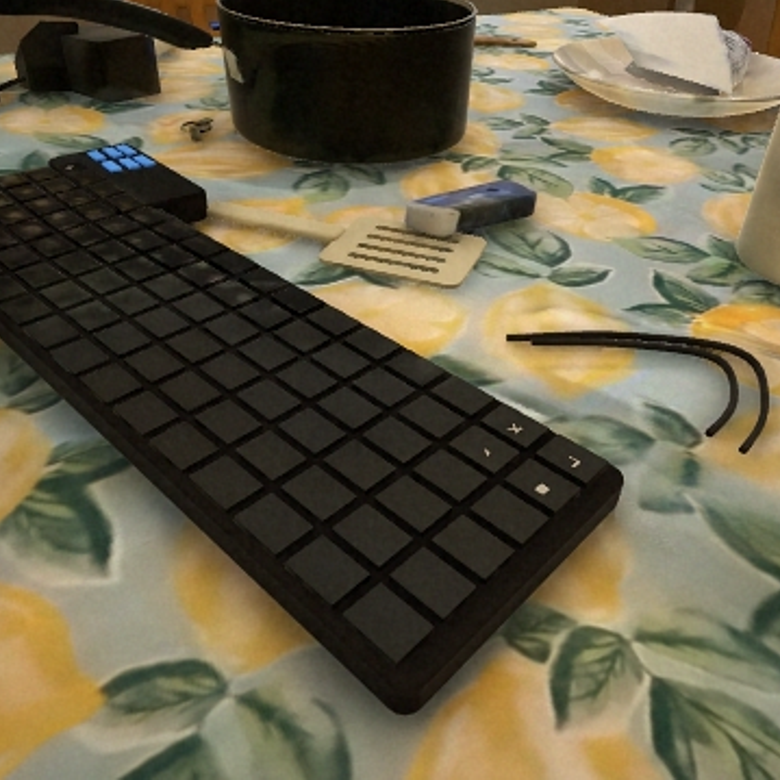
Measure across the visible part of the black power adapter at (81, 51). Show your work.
Real size ≈ 5.4 cm
Endpoints: (77, 92), (85, 26)
Size in the image = √((85 - 77)² + (92 - 26)²) = 66 px
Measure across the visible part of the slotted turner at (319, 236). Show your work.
Real size ≈ 15.7 cm
Endpoints: (206, 215), (475, 265)
Size in the image = √((475 - 206)² + (265 - 215)²) = 274 px
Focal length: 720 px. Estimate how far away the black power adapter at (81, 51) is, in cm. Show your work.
Distance = focal length · real size / size in the image = 720 · 5.4 / 66 = 58.9 cm
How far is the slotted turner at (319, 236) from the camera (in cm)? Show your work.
Distance = focal length · real size / size in the image = 720 · 15.7 / 274 = 41.3 cm
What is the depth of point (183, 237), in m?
0.354
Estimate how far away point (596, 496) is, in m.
0.225
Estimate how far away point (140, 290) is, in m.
0.311
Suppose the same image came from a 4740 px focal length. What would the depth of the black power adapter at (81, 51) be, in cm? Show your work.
Distance = focal length · real size / size in the image = 4740 · 5.4 / 66 = 387.8 cm
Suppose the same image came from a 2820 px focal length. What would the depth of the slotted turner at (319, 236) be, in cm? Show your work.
Distance = focal length · real size / size in the image = 2820 · 15.7 / 274 = 161.6 cm
